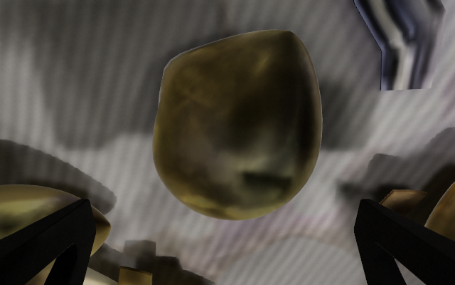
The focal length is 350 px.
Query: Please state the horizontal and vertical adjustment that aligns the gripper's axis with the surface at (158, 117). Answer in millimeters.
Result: Left by 26 millimeters and up by 20 millimeters.
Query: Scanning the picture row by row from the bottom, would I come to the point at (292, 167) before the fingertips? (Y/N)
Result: N.
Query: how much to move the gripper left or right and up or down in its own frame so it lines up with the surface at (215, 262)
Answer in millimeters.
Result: Left by 6 millimeters and down by 81 millimeters.
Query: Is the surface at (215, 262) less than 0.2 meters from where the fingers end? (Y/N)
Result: Y.
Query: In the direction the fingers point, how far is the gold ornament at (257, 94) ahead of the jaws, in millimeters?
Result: 24 millimeters.
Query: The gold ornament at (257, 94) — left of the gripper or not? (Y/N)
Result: N.
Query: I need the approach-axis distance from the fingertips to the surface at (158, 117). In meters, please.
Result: 0.035 meters.
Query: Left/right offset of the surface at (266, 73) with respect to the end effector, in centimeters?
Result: Right by 1.5 centimeters.
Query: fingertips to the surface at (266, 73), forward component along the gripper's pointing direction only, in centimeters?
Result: 2.6 centimeters.
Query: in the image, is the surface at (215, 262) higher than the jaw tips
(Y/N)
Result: N.
